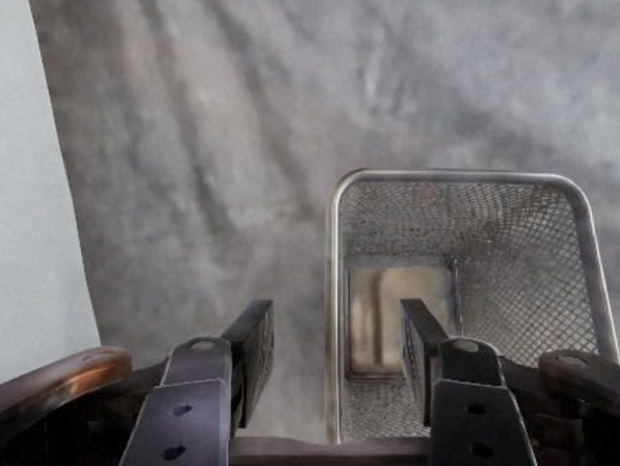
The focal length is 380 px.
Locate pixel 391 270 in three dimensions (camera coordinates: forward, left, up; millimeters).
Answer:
(225, -51, -22)

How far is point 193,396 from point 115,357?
0.028 m

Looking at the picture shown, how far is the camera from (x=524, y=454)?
42 mm

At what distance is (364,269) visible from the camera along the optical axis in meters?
0.225

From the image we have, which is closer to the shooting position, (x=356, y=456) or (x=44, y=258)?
(x=356, y=456)

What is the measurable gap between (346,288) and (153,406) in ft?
0.568

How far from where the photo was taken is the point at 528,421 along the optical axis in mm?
72

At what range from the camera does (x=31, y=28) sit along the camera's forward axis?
0.192 metres

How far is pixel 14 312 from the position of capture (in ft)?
0.464

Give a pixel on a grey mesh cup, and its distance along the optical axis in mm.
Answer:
(357, 304), 221 mm

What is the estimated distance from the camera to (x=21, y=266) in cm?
14.9

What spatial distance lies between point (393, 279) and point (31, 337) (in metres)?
0.168

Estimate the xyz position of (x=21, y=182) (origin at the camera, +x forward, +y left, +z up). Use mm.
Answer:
(161, 113, 21)

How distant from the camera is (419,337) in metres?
0.094

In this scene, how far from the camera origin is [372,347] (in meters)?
0.216

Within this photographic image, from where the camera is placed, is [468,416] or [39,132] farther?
[39,132]

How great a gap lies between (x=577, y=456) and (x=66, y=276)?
0.191 m

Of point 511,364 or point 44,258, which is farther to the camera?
point 44,258
